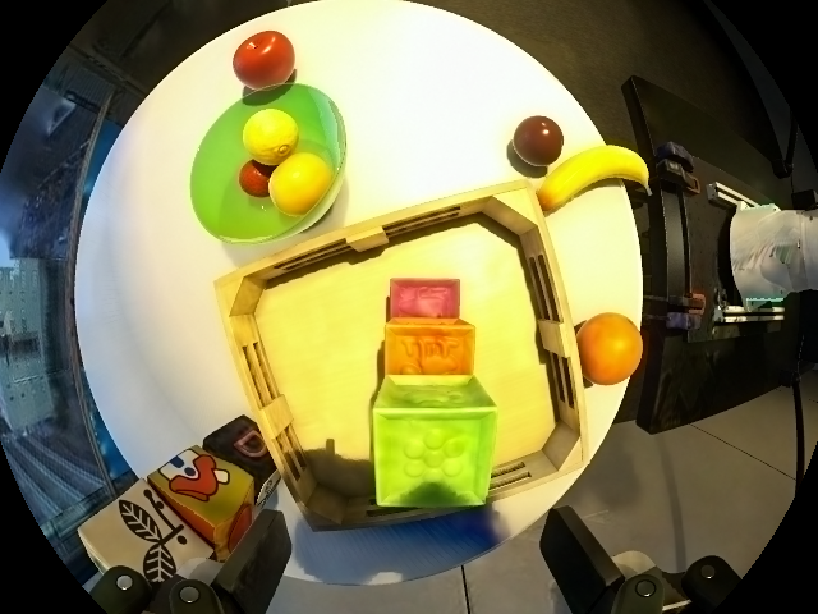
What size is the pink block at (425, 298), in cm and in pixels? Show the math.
Actual span ≈ 5.3 cm
Opposite edges: (390, 298), (459, 298)
Span in the image = 459 - 390 = 69 px
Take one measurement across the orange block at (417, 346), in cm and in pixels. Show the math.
Actual span ≈ 5.3 cm
Opposite edges: (385, 346), (475, 346)
Span in the image = 475 - 385 = 90 px
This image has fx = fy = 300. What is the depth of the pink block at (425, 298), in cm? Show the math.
Distance from the camera = focal length · actual span / span in the image = 300 · 5.3 / 69 = 23.0 cm
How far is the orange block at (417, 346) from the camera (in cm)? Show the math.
Distance from the camera = focal length · actual span / span in the image = 300 · 5.3 / 90 = 17.7 cm
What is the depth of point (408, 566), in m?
0.300
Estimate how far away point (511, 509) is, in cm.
29.1
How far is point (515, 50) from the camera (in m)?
0.265
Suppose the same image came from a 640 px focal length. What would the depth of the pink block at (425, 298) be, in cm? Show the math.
Distance from the camera = focal length · actual span / span in the image = 640 · 5.3 / 69 = 49.2 cm
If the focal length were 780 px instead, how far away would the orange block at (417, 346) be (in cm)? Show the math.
Distance from the camera = focal length · actual span / span in the image = 780 · 5.3 / 90 = 45.9 cm
